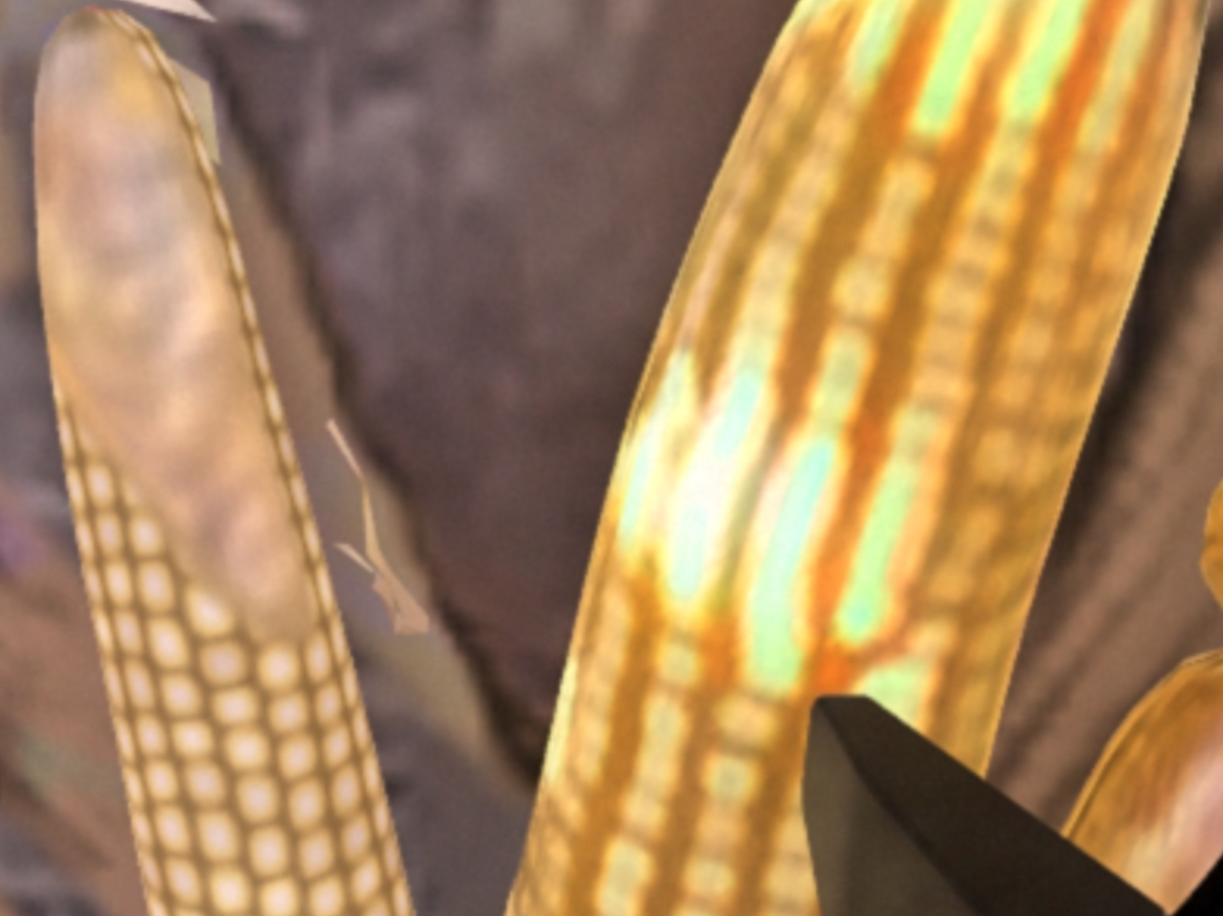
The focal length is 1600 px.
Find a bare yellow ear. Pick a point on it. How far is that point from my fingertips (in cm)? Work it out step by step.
Where the fingertips would meet: at (400, 753), depth ≈ 12.5 cm
Bare yellow ear: at (217, 598), depth ≈ 19.2 cm
Forward = object depth − fingertip depth = 19.2 − 12.5 = 6.7 cm
Right of the fingertips ≈ -2.4 cm
Down from the fingertips ≈ -0.9 cm
Total distance = √(forward² + right² + down²) = √(6.7² + (-2.4)² + (-0.9)²) = 7.2 cm
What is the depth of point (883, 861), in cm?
10.4
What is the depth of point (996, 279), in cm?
16.9
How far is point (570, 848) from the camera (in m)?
0.189
